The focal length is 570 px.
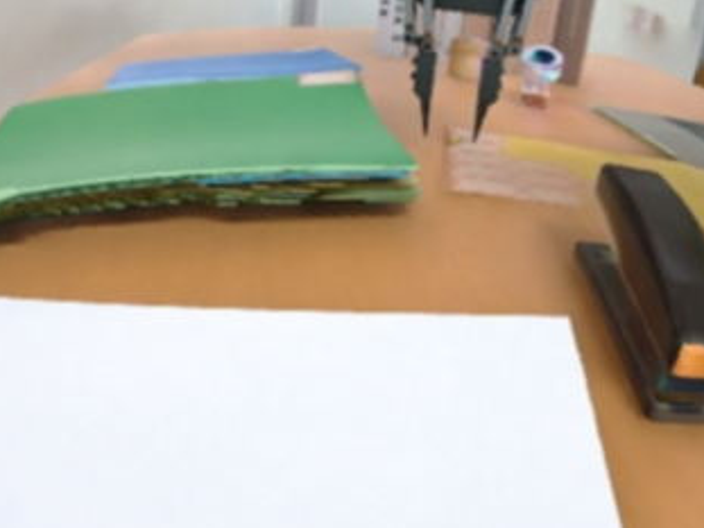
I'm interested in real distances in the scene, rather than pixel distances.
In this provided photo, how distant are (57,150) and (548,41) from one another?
64.5 centimetres

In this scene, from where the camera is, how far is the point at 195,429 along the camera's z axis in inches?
5.46

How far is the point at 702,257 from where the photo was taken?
0.570 ft

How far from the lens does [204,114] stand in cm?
39.5

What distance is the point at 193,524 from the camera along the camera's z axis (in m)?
0.12

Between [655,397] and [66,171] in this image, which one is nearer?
[655,397]

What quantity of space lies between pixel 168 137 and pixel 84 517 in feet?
0.91

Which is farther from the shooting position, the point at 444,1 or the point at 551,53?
the point at 551,53

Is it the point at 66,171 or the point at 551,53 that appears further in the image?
the point at 551,53

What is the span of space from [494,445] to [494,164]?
0.934 ft

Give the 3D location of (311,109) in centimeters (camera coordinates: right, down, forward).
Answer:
(-3.1, -10.9, 39.7)

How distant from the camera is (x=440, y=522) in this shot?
116 millimetres

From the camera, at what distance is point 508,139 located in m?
0.44

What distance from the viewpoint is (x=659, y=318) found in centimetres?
16.4

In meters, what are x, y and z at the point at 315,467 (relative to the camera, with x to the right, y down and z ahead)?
(-0.010, 0.048, 0.130)

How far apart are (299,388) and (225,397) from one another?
20mm

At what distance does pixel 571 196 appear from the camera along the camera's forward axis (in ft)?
1.13
